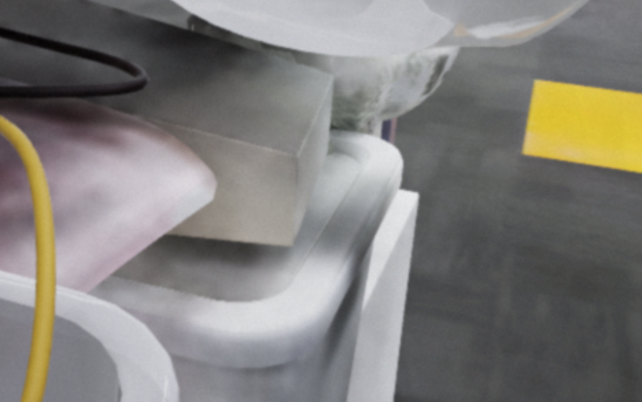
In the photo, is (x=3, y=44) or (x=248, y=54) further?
(x=248, y=54)

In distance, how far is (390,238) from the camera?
913mm

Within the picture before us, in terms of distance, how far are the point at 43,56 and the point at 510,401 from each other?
35.60 inches

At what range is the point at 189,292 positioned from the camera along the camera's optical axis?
0.47 meters

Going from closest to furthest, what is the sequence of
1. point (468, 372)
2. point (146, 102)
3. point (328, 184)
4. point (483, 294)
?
point (146, 102) → point (328, 184) → point (468, 372) → point (483, 294)

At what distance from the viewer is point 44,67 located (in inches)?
18.78

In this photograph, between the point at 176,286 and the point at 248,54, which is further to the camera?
the point at 248,54

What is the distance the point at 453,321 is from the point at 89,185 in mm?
1097

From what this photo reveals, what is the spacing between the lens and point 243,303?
1.459 feet

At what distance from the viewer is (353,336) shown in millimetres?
673

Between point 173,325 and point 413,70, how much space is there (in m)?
0.35

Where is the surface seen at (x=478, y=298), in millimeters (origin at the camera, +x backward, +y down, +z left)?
(-1434, 163, -263)

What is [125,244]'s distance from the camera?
334 mm

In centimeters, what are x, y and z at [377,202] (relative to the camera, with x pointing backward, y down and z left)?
(-56.6, 0.1, -3.8)

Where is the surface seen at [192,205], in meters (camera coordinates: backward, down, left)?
(-0.376, 0.002, 0.057)

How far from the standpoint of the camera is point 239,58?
56.5cm

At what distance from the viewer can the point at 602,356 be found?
4.299 feet

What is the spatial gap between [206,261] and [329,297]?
0.272 feet

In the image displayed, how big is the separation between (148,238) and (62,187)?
43 millimetres

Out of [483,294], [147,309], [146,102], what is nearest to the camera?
[147,309]

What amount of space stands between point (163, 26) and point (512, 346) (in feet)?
2.96

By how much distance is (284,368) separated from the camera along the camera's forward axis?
0.46 m

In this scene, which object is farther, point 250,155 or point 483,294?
point 483,294
